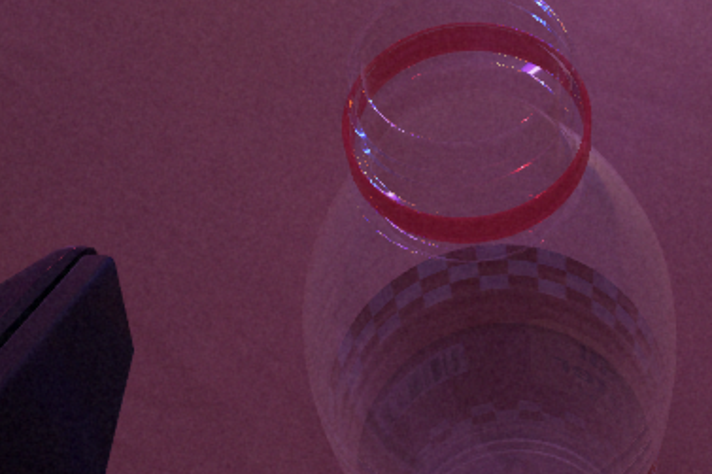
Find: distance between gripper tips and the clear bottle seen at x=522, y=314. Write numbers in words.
three inches

